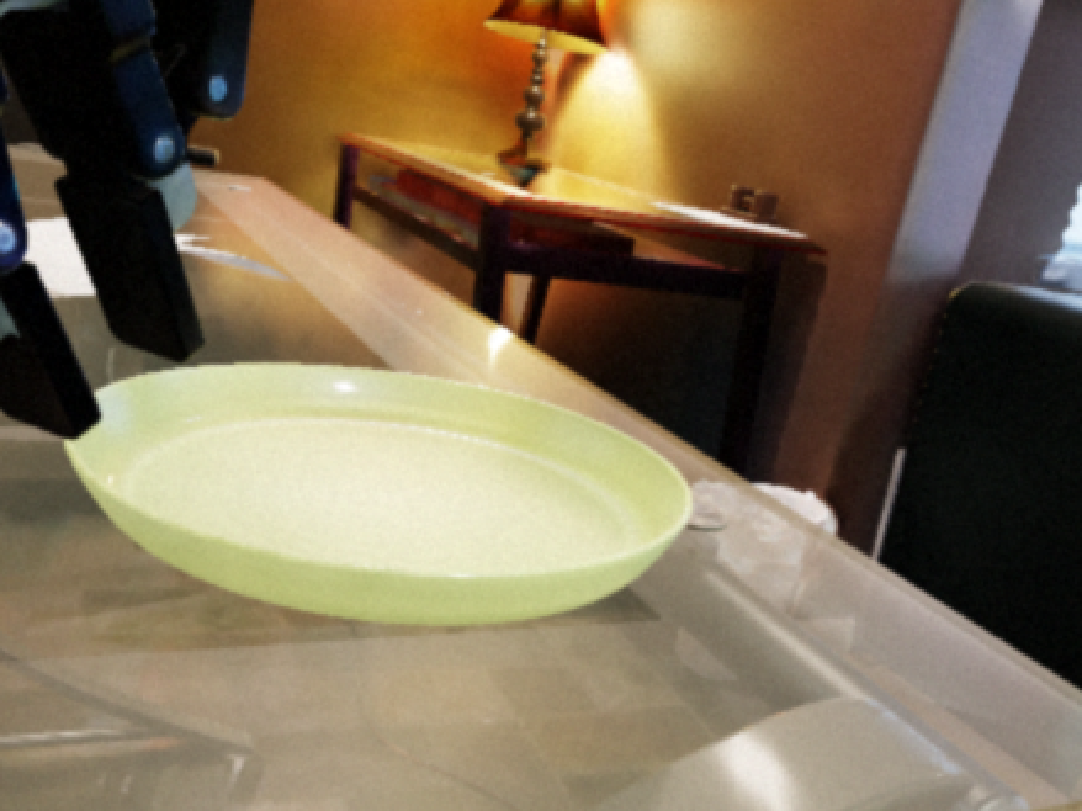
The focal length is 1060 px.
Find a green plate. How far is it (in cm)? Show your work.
Position in the image: (255, 501)
Edge pixels: (69, 457), (677, 533)
Size in pixels = √((677 - 69)² + (533 - 457)²) = 613 px
Actual size ≈ 17.8 cm
Distance = focal length · actual size / size in pixels = 1060 · 17.8 / 613 = 30.8 cm
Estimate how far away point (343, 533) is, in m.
0.301
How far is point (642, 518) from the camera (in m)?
0.347
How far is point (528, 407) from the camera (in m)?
0.405
